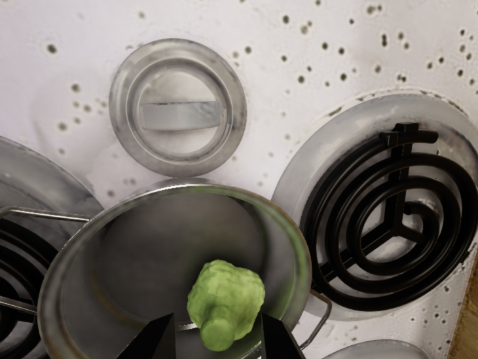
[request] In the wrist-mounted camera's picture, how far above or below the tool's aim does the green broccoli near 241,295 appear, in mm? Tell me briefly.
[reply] Jog 8 mm up.
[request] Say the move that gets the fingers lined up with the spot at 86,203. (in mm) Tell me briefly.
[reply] It needs 57 mm to the left and 49 mm up.
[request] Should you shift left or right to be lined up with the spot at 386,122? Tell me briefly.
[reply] My answer: right.
